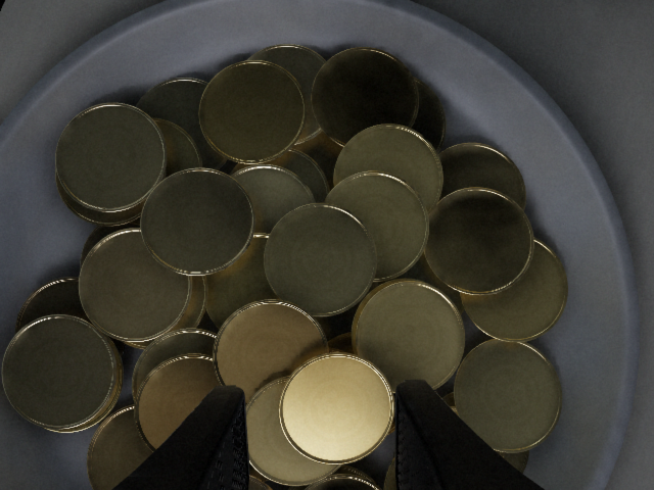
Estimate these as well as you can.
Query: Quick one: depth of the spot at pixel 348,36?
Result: 185 mm.
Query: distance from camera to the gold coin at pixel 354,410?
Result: 170 mm.
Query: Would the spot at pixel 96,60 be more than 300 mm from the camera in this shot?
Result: No.
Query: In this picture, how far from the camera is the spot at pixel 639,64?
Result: 195 mm.
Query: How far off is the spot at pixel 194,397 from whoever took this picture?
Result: 172 mm.
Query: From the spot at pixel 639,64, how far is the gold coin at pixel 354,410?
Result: 146 mm.
